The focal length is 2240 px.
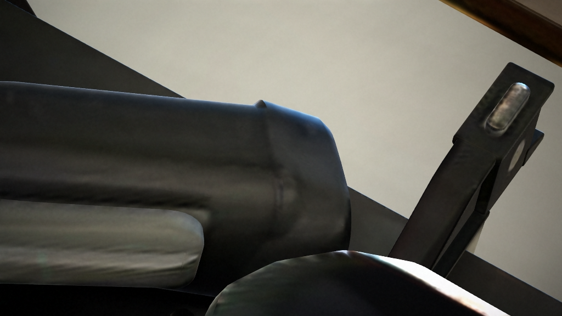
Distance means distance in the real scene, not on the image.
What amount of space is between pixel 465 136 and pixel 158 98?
0.278ft

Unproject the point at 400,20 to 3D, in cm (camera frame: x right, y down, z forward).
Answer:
(9.0, -10.4, 168.4)

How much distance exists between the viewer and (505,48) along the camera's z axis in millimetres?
1681

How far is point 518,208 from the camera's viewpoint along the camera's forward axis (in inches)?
62.17

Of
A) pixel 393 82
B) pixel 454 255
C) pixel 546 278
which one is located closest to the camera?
pixel 454 255

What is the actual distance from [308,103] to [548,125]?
0.177 m

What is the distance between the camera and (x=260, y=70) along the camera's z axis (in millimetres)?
1630

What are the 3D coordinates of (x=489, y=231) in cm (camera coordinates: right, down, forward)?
(14.5, 5.1, 156.2)

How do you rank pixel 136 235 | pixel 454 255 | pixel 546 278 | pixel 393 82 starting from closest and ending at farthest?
pixel 136 235
pixel 454 255
pixel 546 278
pixel 393 82

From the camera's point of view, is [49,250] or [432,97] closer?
[49,250]

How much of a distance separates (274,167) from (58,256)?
2.23 inches

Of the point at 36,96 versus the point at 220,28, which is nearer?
the point at 36,96

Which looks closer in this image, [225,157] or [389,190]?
[225,157]

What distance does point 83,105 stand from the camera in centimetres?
54.6

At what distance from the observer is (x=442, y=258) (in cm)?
58.9

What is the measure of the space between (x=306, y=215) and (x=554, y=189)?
3.508 ft

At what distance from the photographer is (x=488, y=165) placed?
580 mm

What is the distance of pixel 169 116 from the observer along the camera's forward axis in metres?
0.549

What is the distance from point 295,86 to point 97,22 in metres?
0.153

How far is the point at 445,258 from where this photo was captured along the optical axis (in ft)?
1.933

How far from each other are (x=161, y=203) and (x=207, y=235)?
0.62 inches

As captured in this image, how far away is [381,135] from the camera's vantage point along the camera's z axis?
1606 millimetres

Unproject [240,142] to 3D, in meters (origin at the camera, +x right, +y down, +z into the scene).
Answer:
(-0.010, -0.004, 0.548)
